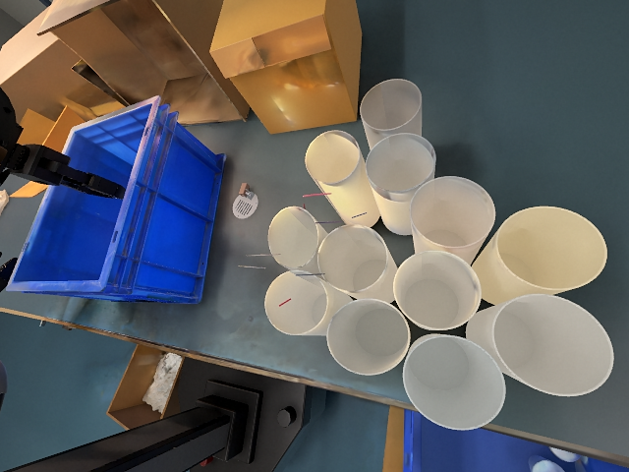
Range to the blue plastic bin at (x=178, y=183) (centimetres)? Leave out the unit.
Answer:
59.5
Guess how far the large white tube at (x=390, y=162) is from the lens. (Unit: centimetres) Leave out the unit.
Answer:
42.5
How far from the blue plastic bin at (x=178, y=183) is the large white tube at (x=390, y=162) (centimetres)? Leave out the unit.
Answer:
45.6
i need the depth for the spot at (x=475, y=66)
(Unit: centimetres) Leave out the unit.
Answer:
55.8
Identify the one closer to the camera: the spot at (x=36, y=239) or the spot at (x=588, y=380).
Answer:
spot at (x=588, y=380)
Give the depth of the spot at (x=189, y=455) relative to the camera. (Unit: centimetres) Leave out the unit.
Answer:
73.2
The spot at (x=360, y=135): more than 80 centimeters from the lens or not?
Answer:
no
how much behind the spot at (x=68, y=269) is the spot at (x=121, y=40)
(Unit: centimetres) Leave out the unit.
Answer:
21.1
